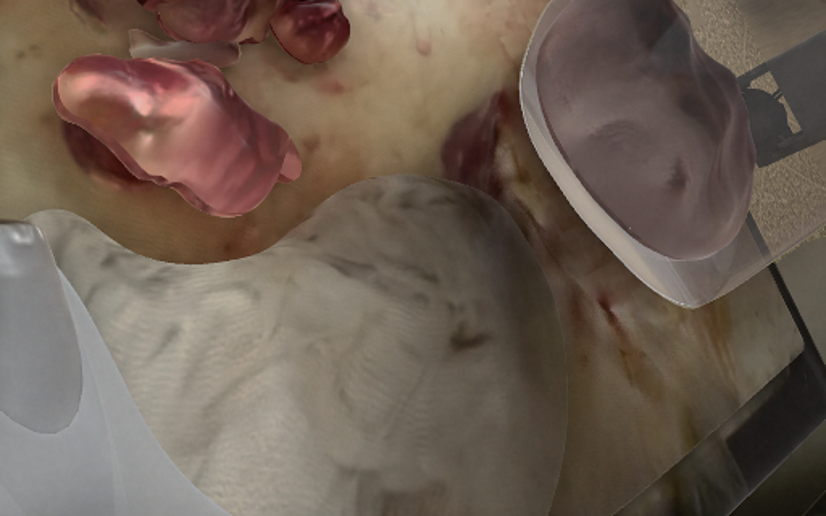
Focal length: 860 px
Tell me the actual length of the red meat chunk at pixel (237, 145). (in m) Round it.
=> 0.09 m
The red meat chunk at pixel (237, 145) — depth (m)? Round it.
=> 0.38 m
